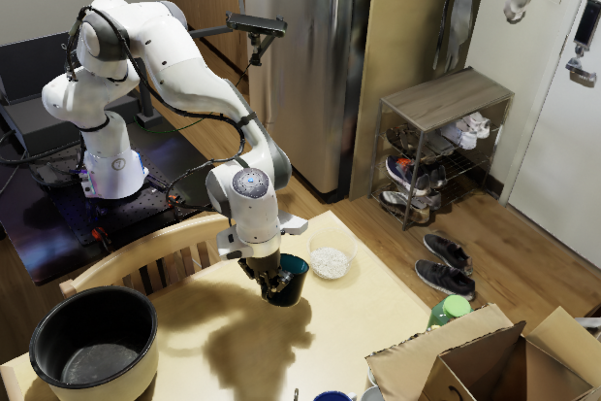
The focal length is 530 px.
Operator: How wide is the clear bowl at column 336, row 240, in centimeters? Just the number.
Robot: 13
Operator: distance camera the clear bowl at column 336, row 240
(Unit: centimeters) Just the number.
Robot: 150
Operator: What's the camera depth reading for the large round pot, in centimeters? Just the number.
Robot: 122
